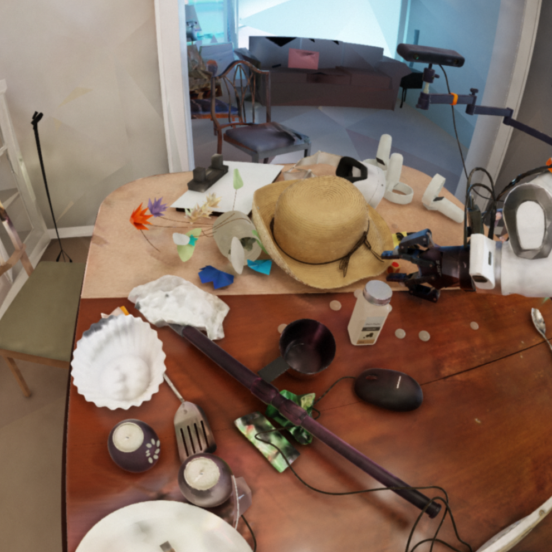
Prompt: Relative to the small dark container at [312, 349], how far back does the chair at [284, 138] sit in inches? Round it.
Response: 64 in

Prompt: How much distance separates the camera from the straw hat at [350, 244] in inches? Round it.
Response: 26 in

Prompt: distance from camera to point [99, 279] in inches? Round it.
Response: 26 in

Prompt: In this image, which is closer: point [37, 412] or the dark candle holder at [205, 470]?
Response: the dark candle holder at [205, 470]

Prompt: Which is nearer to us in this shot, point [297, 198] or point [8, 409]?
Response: point [297, 198]

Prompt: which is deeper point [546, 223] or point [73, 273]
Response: point [73, 273]

